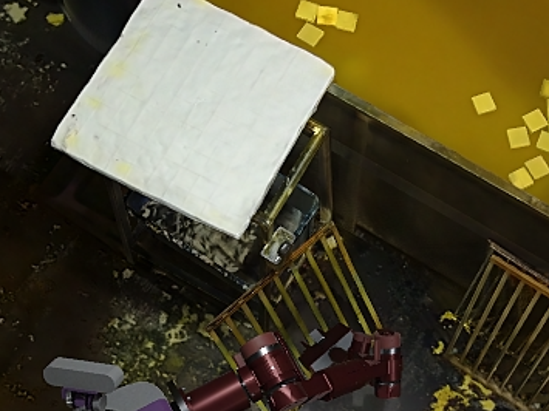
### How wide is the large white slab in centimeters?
Width-wise, the large white slab comes in at 52 centimetres.

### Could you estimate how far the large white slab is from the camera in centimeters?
The large white slab has a depth from the camera of 323 centimetres.

